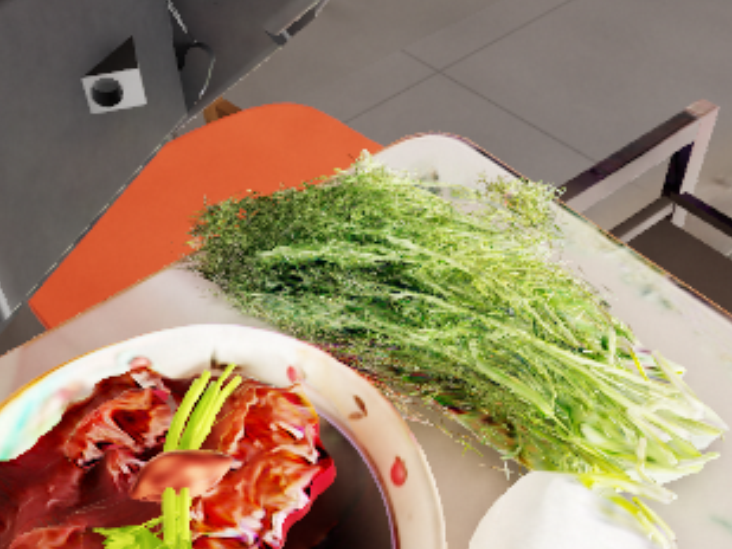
Taking depth into account, the crumpled white sheet located at column 536, row 533 and the point at column 31, row 24 are 28.2 centimetres apart.
In the comparison between the crumpled white sheet located at column 536, row 533 and the point at column 31, row 24, the closer to the camera is the point at column 31, row 24.
The depth gap between the point at column 240, row 36 and the farther point at column 356, row 467 is 15.7 centimetres.
From the viewpoint of this photo, the point at column 280, row 15 is 22.9 centimetres away.
The camera sees the point at column 536, row 443 at a depth of 42.0 centimetres.
The range from the camera to the point at column 572, row 330 is 43.2 centimetres.
